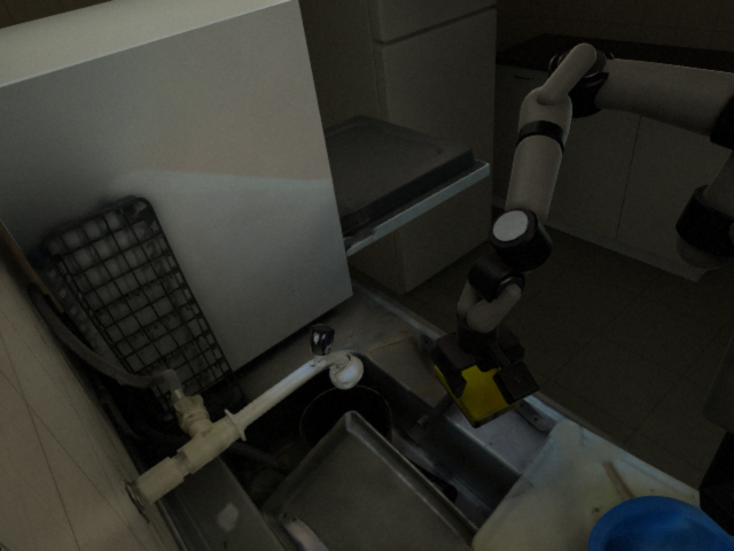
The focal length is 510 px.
Are the camera and the wire rack at pixel (x=145, y=212) separated by more than 1 m?
no
From the surface at (x=700, y=342), how far is the dark grey slab at pixel (x=408, y=171)? [m] No need to be exact.
roughly 1.7 m
Are the camera and the dark grey slab at pixel (x=408, y=171) separated by more than 2 m?
no
Which object lies further away from the lens, the surface at (x=375, y=276) or the surface at (x=670, y=156)?
The surface at (x=375, y=276), it's more distant.
From the camera's point of view, which is nearer: the surface at (x=700, y=342) or the surface at (x=729, y=114)?
Should be the surface at (x=729, y=114).
closest to cam between the black tap knob at pixel (x=320, y=342) and the surface at (x=375, y=495)?
Closer: the black tap knob at pixel (x=320, y=342)
What depth would a depth sensor at the camera report for the surface at (x=603, y=315)? [m] No need to be exact.
Roughly 2.3 m from the viewpoint.
